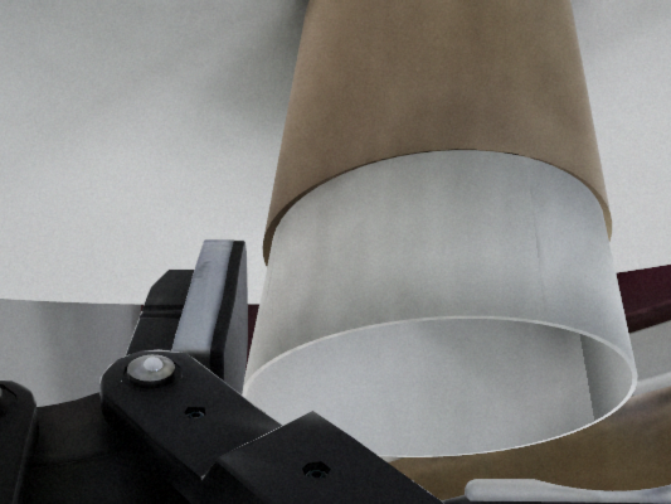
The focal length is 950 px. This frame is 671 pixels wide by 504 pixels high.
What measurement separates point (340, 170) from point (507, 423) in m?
0.078

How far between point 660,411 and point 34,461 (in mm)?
381

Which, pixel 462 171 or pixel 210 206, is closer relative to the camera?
pixel 462 171

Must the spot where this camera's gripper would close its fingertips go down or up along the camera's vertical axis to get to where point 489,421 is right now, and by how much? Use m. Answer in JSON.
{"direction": "down", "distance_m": 0.037}

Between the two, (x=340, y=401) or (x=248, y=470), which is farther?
(x=340, y=401)

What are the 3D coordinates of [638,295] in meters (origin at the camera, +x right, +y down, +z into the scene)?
(0.144, 0.021, 0.449)

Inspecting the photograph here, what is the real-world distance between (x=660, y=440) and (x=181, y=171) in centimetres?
27.1

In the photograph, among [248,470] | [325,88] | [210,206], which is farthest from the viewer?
[210,206]

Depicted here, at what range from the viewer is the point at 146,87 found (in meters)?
0.239

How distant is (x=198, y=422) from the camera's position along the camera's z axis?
0.338 feet

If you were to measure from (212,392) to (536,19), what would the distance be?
0.367 ft

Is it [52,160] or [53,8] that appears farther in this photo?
[52,160]

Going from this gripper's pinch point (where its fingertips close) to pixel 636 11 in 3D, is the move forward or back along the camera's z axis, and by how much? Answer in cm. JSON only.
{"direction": "forward", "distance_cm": 4.6}

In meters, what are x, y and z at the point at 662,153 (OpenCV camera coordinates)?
(0.092, -0.028, 0.265)

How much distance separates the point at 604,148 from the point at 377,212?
12.5 cm

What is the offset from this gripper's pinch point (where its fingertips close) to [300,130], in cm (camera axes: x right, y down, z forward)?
(-3.5, -2.5, 1.6)

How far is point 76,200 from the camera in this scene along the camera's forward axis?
0.286m

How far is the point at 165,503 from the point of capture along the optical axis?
0.367 feet

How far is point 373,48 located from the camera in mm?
180

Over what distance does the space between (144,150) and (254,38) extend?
5.7cm

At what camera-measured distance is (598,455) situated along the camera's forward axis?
0.450m

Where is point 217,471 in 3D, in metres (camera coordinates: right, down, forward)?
(-0.011, 0.021, 0.091)

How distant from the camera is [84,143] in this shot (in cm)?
26.0

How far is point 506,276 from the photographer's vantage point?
0.499ft

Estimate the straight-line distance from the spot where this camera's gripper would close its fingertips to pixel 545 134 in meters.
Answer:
0.025

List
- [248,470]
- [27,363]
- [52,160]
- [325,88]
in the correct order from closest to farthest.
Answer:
[248,470] → [325,88] → [52,160] → [27,363]

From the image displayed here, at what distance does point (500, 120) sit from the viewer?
168mm
